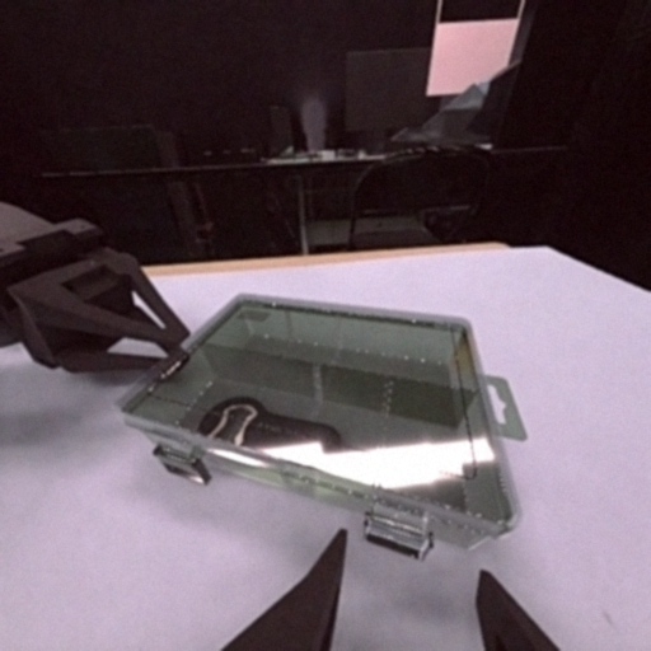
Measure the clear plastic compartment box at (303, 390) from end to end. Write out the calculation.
Actual span ≈ 19.7 cm
Edge pixels: (176, 346), (509, 463)
Span in the image = sqrt((509 - 176)^2 + (463 - 346)^2) = 353 px
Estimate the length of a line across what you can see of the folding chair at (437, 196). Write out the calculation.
Actual span ≈ 44.9 cm
Edge pixels: (352, 202), (484, 193)
Span in the image = sqrt((484 - 352)^2 + (202 - 193)^2) = 132 px
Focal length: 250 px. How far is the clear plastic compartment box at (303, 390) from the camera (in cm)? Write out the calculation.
Depth = focal length * actual span / span in the image = 250 * 19.7 / 353 = 14.0 cm
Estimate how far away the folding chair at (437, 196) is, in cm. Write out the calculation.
Depth = focal length * actual span / span in the image = 250 * 44.9 / 132 = 85.0 cm
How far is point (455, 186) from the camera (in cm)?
80.0
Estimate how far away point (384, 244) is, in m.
1.10
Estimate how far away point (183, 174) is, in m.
0.93
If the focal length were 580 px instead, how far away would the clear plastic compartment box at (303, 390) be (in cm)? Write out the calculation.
Depth = focal length * actual span / span in the image = 580 * 19.7 / 353 = 32.4 cm
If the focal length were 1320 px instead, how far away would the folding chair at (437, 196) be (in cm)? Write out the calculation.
Depth = focal length * actual span / span in the image = 1320 * 44.9 / 132 = 449.0 cm
